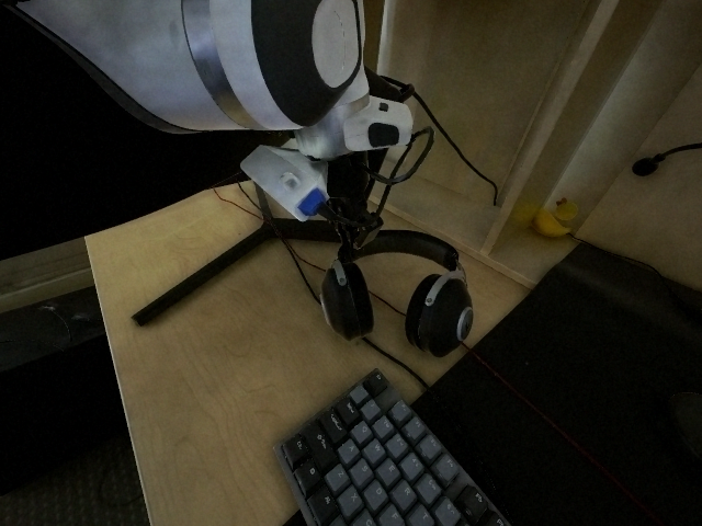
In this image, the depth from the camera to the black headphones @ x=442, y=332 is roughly 30.8 cm.
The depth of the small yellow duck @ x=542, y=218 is 59.5 cm.
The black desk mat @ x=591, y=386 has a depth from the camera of 33.8 cm.
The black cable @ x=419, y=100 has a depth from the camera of 40.4 cm.
